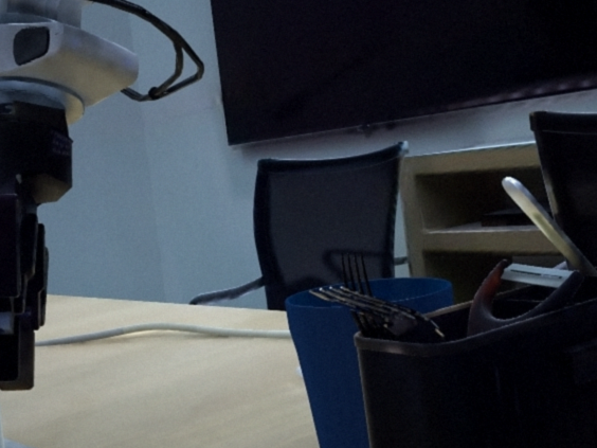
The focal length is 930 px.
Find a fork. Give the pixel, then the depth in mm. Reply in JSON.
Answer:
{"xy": [400, 323], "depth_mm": 373}

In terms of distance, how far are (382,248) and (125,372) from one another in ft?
4.963

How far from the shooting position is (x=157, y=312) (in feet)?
4.291

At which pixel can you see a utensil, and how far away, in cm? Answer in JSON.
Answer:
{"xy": [518, 194], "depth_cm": 47.8}

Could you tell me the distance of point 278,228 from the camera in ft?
7.287

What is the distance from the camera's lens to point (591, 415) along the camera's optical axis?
415mm

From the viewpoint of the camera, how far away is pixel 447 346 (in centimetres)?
36.5

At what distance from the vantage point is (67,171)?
0.592 meters

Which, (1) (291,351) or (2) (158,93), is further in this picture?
(1) (291,351)

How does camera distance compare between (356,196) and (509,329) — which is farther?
(356,196)

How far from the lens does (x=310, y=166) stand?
214.6 centimetres

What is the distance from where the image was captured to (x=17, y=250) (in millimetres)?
526

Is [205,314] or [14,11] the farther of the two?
[205,314]

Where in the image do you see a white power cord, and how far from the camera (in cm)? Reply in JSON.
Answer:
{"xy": [97, 336], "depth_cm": 112.5}

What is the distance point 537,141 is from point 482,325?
45.93 inches

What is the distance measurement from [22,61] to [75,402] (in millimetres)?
380

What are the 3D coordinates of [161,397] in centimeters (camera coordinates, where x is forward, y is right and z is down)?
(81.1, -12.0, 15.2)

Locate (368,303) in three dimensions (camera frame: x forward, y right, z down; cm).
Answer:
(35.3, 2.7, 3.0)

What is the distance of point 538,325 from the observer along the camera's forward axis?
396 millimetres

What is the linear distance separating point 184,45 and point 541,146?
1.095 m
